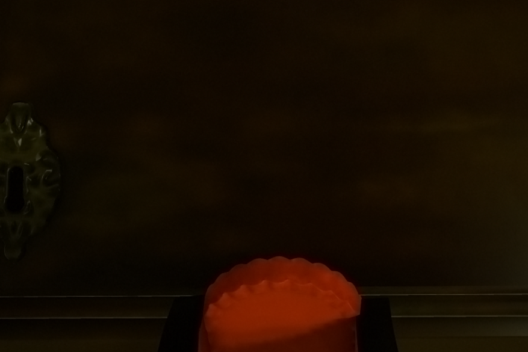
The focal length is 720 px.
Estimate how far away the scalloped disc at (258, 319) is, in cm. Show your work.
Physical size ~ 2.9 cm
Edge pixels: (202, 315), (355, 328)
Size in pixels = sqrt((355 - 202)**2 + (328 - 315)**2) = 154 px
Distance = focal length * physical size / size in pixels = 720 * 2.9 / 154 = 13.6 cm
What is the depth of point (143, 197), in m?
0.244
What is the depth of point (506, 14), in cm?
24.9
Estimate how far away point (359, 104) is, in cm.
24.6
